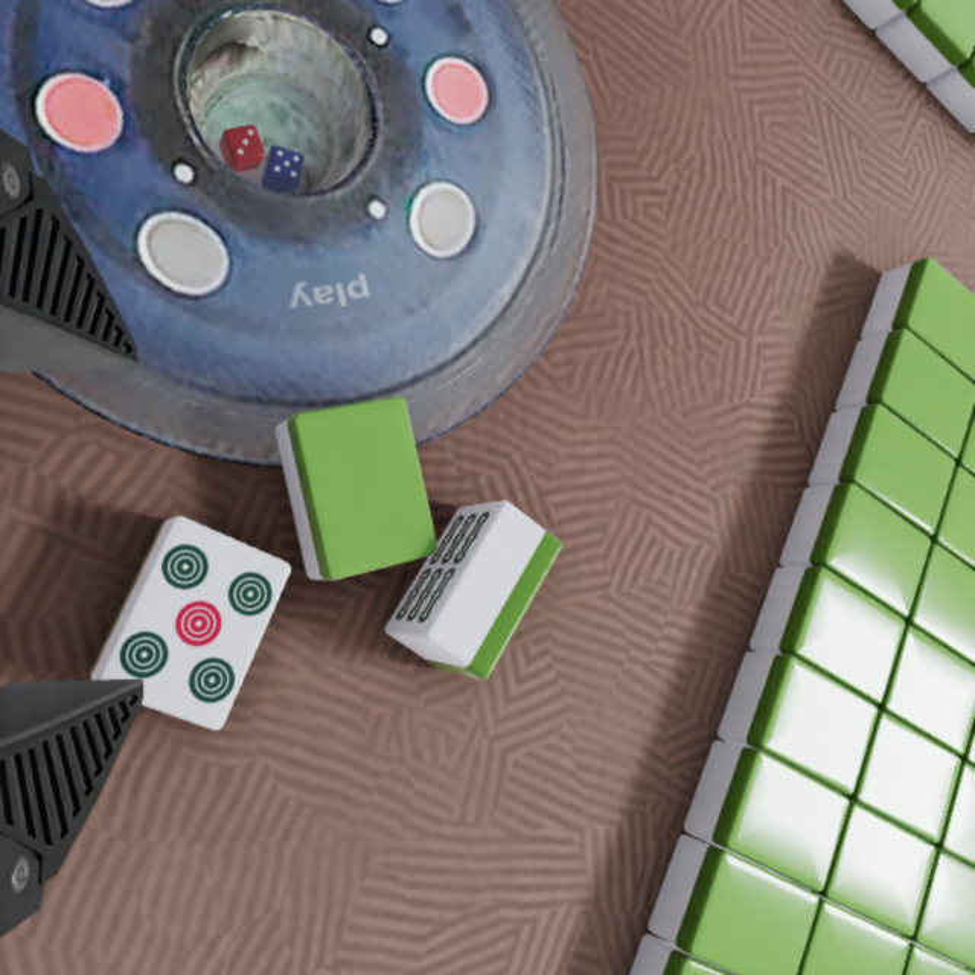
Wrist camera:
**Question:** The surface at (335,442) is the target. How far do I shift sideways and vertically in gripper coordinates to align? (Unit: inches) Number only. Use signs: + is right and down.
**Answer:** (1.5, -0.9)

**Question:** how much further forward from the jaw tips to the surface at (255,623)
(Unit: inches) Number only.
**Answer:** 2.5

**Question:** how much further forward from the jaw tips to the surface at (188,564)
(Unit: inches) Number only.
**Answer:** 2.2

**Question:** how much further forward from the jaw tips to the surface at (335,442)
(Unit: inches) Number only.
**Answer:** 3.0

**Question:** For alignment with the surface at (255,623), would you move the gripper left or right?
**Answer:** right

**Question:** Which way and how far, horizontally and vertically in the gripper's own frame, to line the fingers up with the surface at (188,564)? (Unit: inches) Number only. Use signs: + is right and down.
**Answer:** (0.1, 0.4)

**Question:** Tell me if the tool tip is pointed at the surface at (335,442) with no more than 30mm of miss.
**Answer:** no

